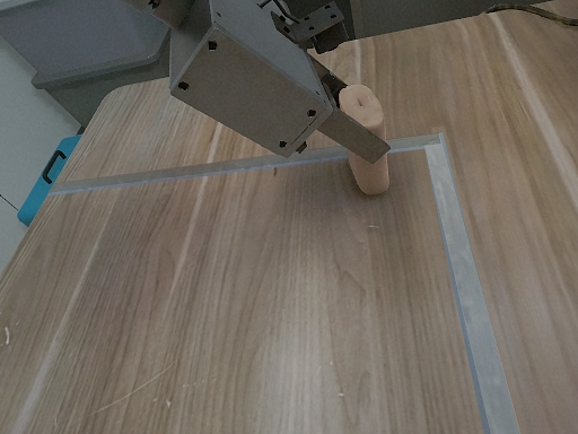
### Do you think the point at (107,16) or the beige rounded block at (361,109) is closer to the camera?
The beige rounded block at (361,109).

### Depth check: which is nearer the camera, the point at (400,305) or the point at (463,179)?
The point at (400,305).

### which one is more distant the point at (346,379) or the point at (125,114)
The point at (125,114).

### Range to the point at (191,25)?
Around 9.1 inches.

